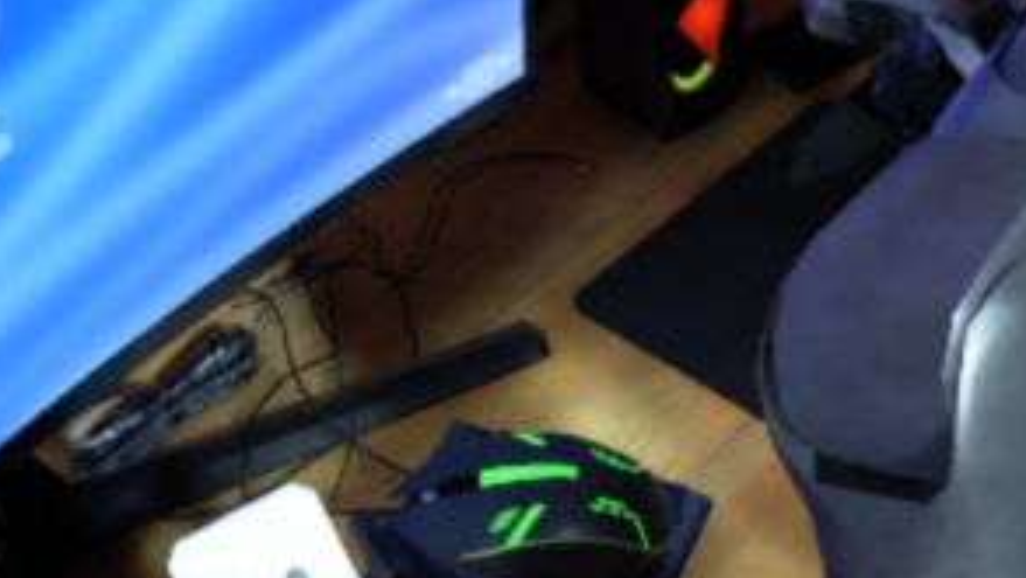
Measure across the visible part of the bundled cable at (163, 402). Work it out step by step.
True span ≈ 11.5 cm
Edges: (70, 458), (262, 345)
Span in the image = √((262 - 70)² + (458 - 345)²) = 223 px
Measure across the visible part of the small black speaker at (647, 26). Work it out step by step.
True span ≈ 9.3 cm
Edges: (578, 33), (745, 18)
Span in the image = √((745 - 578)² + (33 - 18)²) = 168 px
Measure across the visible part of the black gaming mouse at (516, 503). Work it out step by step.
True span ≈ 12.0 cm
Edges: (399, 483), (672, 531)
Span in the image = √((672 - 399)² + (531 - 483)²) = 277 px
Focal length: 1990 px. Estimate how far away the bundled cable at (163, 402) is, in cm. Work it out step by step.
Depth = focal length × true span / span in the image = 1990 × 11.5 / 223 = 102.6 cm
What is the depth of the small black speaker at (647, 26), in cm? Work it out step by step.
Depth = focal length × true span / span in the image = 1990 × 9.3 / 168 = 110.2 cm
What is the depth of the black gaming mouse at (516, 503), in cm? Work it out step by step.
Depth = focal length × true span / span in the image = 1990 × 12.0 / 277 = 86.2 cm
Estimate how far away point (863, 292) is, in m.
0.537
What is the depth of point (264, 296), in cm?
103.5
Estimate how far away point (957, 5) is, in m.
0.839
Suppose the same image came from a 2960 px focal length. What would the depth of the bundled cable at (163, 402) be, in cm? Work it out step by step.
Depth = focal length × true span / span in the image = 2960 × 11.5 / 223 = 152.6 cm
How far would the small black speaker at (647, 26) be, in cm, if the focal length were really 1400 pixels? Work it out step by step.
Depth = focal length × true span / span in the image = 1400 × 9.3 / 168 = 77.5 cm
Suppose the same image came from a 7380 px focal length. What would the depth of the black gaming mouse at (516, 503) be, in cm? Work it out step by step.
Depth = focal length × true span / span in the image = 7380 × 12.0 / 277 = 319.7 cm
